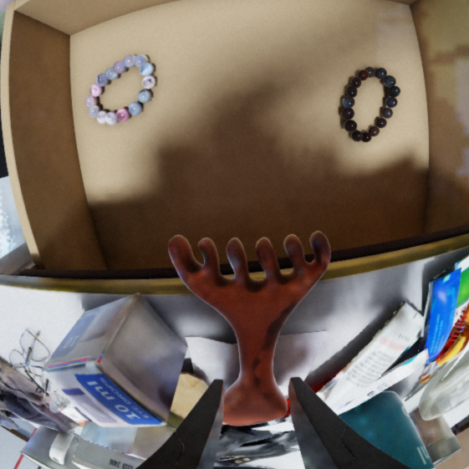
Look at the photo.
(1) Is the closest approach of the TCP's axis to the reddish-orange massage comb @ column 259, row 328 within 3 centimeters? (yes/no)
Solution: Yes
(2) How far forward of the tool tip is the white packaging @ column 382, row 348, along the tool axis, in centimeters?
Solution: 2.5 centimeters
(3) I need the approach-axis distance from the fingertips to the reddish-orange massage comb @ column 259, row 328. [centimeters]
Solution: 2.0 centimeters
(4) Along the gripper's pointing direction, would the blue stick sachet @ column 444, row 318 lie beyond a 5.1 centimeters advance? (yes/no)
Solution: No
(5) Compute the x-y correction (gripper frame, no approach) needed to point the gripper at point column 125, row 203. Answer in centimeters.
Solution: 12.9 centimeters to the left and 3.1 centimeters up
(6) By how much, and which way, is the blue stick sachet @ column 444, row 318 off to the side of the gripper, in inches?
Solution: 4.7 inches to the right
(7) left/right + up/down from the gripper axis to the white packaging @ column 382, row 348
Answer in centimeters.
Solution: 7.9 centimeters to the right and 1.8 centimeters down
